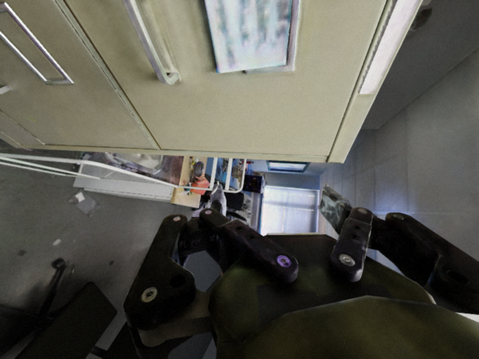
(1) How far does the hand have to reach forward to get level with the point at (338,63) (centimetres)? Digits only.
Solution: 5.5
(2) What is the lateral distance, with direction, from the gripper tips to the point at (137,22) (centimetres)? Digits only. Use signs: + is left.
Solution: 12.1
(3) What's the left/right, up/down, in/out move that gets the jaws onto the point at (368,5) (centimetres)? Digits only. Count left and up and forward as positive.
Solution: [-7.7, 15.5, 3.0]
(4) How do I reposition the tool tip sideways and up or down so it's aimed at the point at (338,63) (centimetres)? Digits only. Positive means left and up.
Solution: [-7.2, 11.9]
